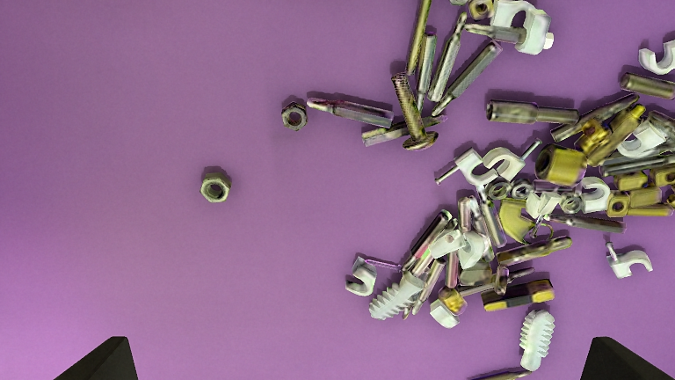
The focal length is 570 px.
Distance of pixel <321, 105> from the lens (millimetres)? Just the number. 190
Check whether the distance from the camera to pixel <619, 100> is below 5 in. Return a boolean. false
